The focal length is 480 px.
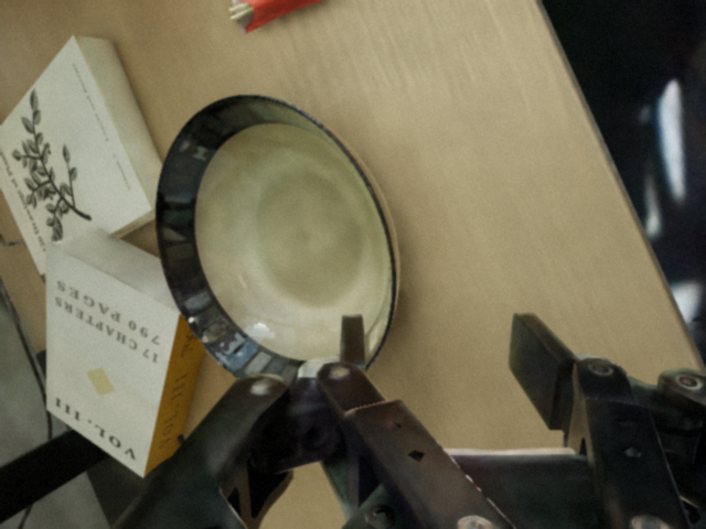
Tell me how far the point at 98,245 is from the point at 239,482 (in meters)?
0.402

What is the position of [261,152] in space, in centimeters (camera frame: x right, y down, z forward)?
(-6.4, -7.9, 33.8)

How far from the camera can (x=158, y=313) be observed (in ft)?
1.335

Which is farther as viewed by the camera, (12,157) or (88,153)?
(12,157)

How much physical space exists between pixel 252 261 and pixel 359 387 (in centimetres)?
28.2

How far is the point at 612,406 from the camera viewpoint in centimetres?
9.8

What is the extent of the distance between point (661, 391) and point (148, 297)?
37.9cm

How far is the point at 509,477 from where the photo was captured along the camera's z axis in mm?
89

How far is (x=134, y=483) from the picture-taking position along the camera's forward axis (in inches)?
23.42

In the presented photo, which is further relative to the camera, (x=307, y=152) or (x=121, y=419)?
(x=121, y=419)

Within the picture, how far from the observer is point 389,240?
0.836ft

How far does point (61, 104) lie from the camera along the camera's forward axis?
429mm

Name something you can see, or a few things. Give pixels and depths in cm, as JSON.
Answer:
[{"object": "white book", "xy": [102, 281], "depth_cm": 41.3}]

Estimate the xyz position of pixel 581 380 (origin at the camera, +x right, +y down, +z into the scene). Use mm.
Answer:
(56, 28, 116)

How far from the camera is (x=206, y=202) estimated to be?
36.4cm

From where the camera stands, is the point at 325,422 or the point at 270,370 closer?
the point at 325,422

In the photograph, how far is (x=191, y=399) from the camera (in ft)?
1.618

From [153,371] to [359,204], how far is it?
262mm
